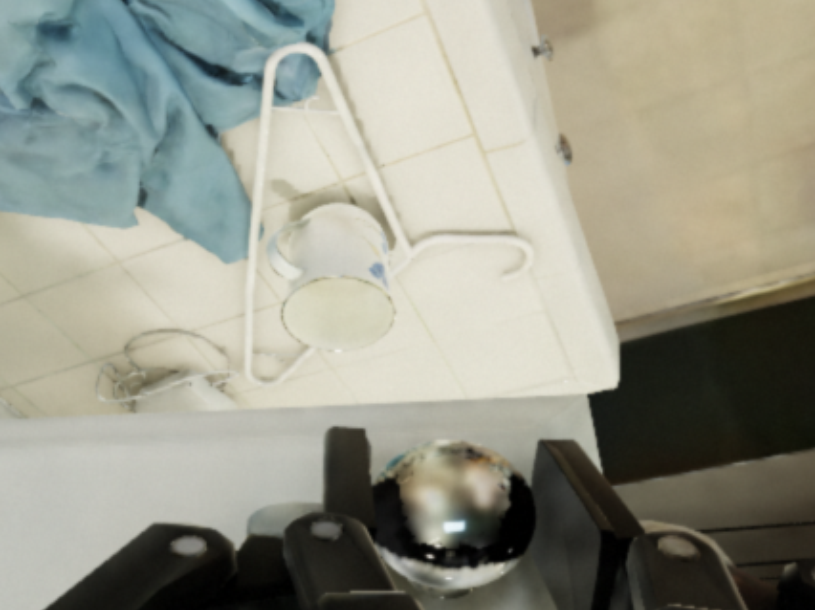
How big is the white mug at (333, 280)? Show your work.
Physical size ≈ 11.9 cm
Edge pixels: (317, 206), (349, 349)
Size in the image = √((349 - 317)² + (349 - 206)²) = 147 px
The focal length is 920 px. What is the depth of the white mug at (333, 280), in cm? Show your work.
Distance = focal length × physical size / size in the image = 920 × 11.9 / 147 = 74.5 cm
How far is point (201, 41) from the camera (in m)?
0.617
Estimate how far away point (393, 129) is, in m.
0.701
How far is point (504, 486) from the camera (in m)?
0.159
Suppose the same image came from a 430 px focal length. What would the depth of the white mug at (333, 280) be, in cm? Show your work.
Distance = focal length × physical size / size in the image = 430 × 11.9 / 147 = 34.8 cm
